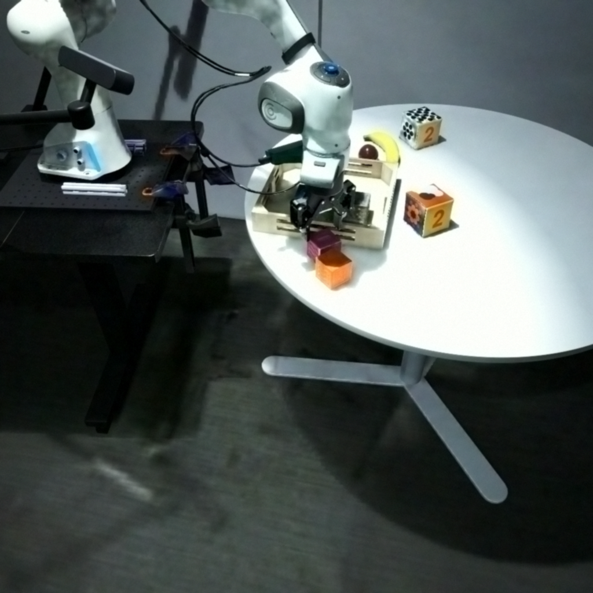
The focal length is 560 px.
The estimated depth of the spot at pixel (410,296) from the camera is 1.14 m.
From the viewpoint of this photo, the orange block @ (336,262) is 1.13 m away.
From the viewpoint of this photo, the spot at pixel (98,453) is 1.70 m away.
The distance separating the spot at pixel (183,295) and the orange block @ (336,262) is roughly 1.17 m.
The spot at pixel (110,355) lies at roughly 1.86 m from the camera.
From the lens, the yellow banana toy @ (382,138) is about 1.52 m away.
